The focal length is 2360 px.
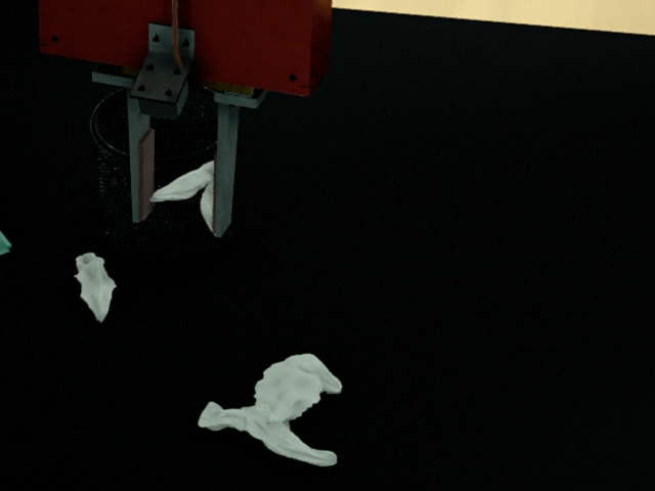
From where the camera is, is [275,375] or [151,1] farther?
[275,375]

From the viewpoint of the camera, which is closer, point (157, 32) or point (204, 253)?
point (157, 32)

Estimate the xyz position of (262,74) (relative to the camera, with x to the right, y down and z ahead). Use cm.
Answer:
(-3.7, -9.7, 133.4)

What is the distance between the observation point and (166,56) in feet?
4.40

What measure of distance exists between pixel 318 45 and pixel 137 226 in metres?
0.23

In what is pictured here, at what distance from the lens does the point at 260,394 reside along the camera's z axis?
142.2 cm

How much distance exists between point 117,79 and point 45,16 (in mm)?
54

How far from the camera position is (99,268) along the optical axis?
1.51 m

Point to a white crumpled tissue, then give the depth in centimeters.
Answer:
(288, 376), 143.1 centimeters

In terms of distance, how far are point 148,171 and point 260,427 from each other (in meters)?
0.17

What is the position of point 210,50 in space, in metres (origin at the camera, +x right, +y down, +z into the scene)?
(-0.066, -0.110, 1.336)

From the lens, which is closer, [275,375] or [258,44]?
[258,44]

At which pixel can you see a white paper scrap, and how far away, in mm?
[98,304], 1488 mm

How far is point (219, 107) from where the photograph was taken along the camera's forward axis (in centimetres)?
136.5

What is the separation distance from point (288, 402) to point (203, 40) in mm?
227

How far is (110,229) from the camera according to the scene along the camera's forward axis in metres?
1.53

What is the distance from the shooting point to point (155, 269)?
1525 mm

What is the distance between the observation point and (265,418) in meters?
1.40

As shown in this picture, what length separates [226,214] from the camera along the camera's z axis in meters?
1.41
